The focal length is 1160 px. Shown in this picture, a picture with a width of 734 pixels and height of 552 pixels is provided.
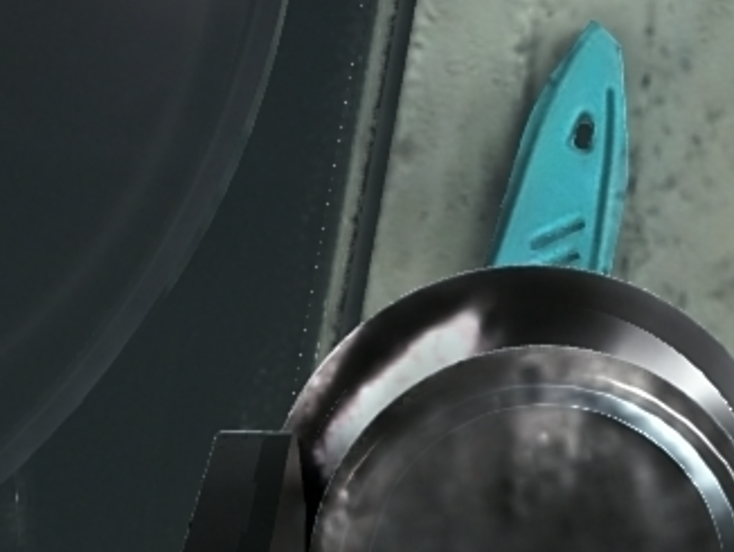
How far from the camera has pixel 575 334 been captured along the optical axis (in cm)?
11.4

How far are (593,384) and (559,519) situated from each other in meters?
0.011

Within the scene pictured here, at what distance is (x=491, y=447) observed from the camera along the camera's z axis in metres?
0.092

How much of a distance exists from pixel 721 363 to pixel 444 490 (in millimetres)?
38

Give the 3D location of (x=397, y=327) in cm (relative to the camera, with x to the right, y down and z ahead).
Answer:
(0.3, 0.5, 11.8)

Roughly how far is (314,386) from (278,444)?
12mm

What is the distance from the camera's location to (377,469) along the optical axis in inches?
3.64

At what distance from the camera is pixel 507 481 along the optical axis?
92mm

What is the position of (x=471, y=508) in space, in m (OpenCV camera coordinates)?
(0.008, 0.018, 0.092)

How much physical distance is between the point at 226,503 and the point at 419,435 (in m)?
0.020

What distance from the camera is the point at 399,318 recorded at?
4.66 inches

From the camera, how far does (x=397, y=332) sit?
11.8 centimetres

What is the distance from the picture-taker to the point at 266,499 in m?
0.101

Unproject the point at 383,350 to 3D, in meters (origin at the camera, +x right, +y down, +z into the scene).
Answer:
(0.002, 0.007, 0.117)

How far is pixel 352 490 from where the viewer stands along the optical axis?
93mm

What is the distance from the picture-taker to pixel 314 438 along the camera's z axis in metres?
0.117
